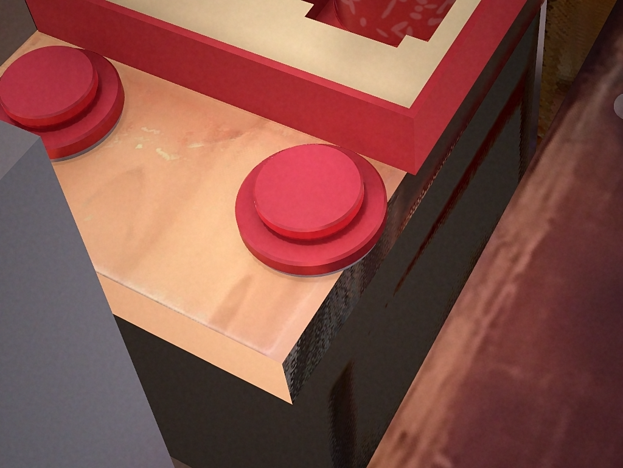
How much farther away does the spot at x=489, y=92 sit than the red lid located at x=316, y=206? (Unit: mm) Roughly 212 mm.
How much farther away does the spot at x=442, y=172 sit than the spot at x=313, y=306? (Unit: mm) Roughly 175 mm.
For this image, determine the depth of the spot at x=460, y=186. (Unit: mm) 886 mm.
